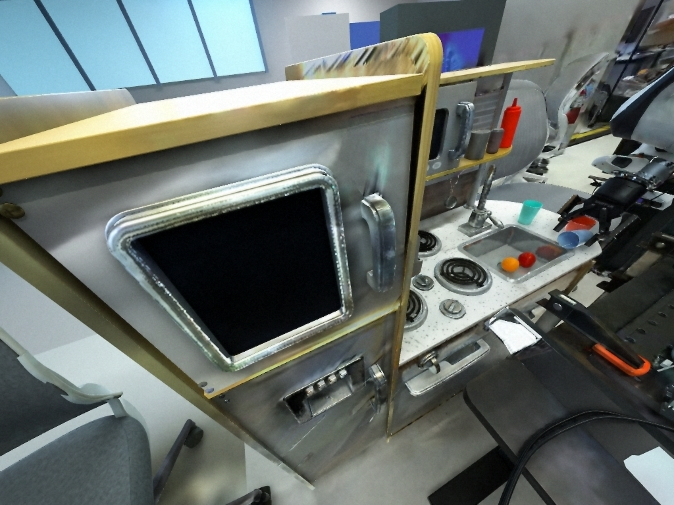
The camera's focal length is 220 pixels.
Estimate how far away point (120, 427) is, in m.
0.473
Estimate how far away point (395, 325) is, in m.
0.345
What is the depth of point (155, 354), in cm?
19.3
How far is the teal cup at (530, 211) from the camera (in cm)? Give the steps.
True size ≈ 7.8 cm
Edge pixels: (526, 224), (534, 200)
Size in pixels = √((534 − 526)² + (224 − 200)²) = 25 px
Depth = focal length × true size / size in pixels = 220 × 7.8 / 25 = 68.6 cm
